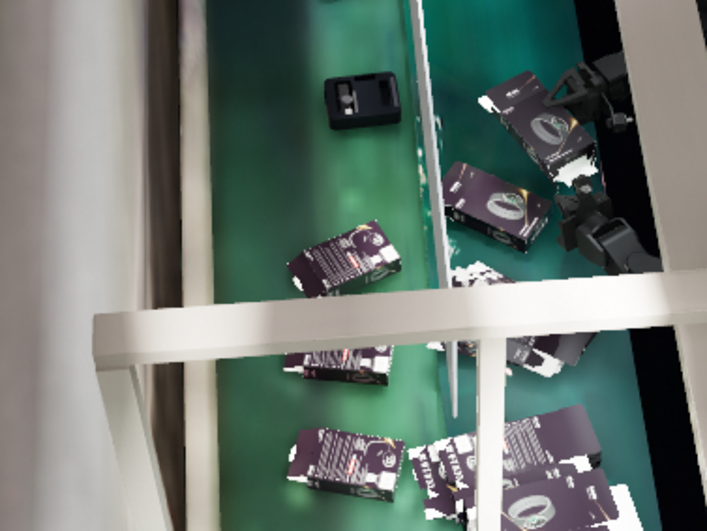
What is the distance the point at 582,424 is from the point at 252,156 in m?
0.903

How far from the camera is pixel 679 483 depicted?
4403mm

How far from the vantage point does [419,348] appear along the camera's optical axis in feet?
12.392

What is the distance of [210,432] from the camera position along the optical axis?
368.5cm

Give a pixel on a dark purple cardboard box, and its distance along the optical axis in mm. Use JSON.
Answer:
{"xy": [571, 143], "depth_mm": 3718}

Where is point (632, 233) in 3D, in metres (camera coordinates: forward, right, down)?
(3.537, 0.466, -0.053)

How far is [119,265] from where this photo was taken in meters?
3.504

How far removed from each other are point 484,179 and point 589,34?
4.532 ft

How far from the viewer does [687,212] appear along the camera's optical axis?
99.86 inches

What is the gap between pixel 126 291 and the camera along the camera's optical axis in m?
3.590

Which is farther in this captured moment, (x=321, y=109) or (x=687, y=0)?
(x=321, y=109)

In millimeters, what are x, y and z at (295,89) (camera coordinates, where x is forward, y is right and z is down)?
(4157, -114, -345)

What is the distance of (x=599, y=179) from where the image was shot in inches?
154.73

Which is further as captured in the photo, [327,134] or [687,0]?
[327,134]

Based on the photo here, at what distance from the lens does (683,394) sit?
14.871 feet

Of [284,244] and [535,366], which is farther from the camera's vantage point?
[284,244]

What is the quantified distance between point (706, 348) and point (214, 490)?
138.7cm

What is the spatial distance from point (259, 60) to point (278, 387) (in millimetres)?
776
